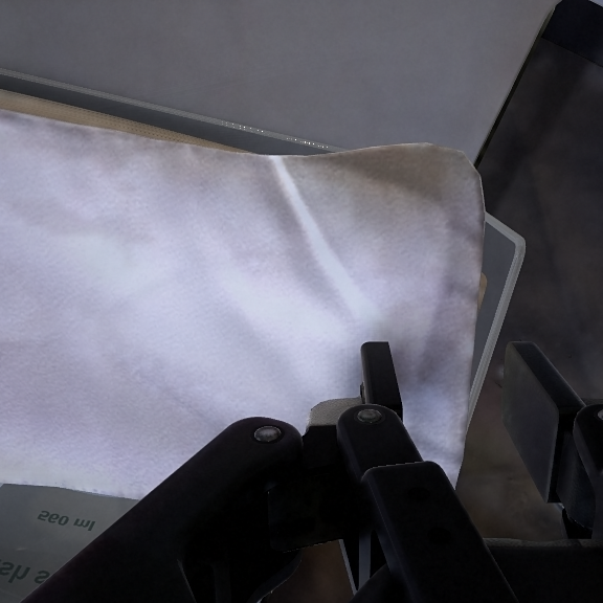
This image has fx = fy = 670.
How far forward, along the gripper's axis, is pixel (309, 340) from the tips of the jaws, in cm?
0.5 cm.
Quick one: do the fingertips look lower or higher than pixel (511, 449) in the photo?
Higher.
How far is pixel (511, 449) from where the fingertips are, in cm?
44.8 cm.
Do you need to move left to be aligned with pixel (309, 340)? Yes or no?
Yes.
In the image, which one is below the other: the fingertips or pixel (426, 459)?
Pixel (426, 459).
